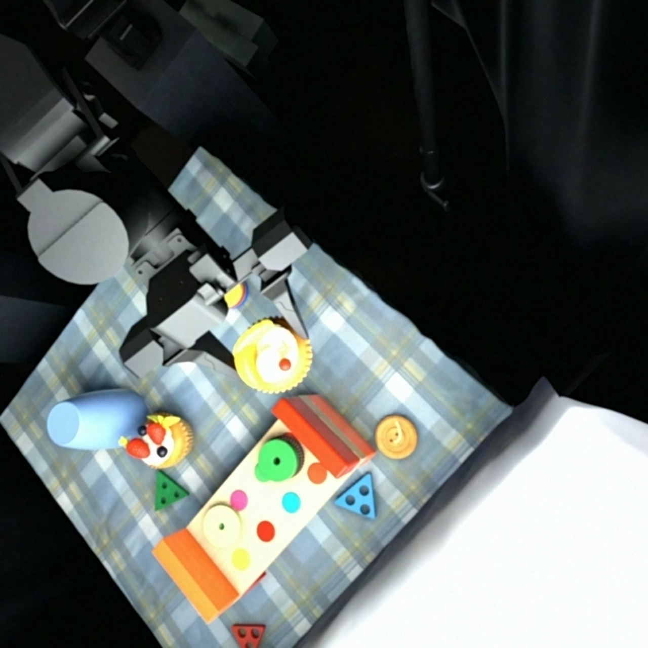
Depth to the strawberry cupcake located at (160, 451), please. Use m. Round it. Just the number. 0.62
Work out how far the blue triangle located at (354, 491) is from the camera's viewpoint. Use m. Round it. Just the number. 0.59
How far off is the wooden bench located at (264, 533) from whoever took this picture (m)? Round it. Just the number. 0.56
Give an estimate of the distance between the point at (103, 301) and the point at (65, 250). Use m. Round it. Just the number. 0.46
What's the depth to the point at (364, 174) (m)? Round it. Just the number. 1.43
